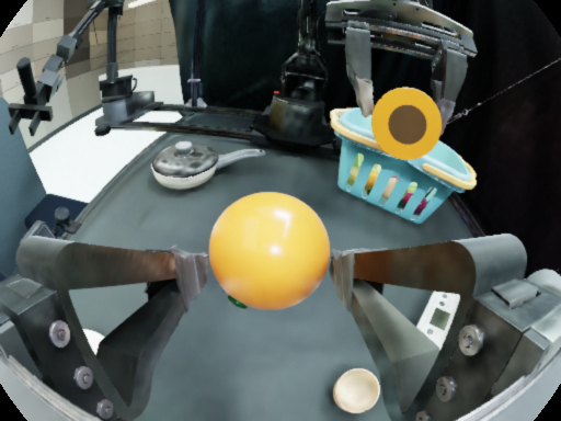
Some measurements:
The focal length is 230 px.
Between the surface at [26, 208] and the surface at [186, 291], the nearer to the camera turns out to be the surface at [186, 291].
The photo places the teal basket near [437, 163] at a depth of 0.261 m.
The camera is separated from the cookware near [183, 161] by 0.327 m.
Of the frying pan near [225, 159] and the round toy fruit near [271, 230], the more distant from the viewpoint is the frying pan.
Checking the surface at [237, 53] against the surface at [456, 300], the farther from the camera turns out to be the surface at [237, 53].
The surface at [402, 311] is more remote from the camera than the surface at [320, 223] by 0.132 m.
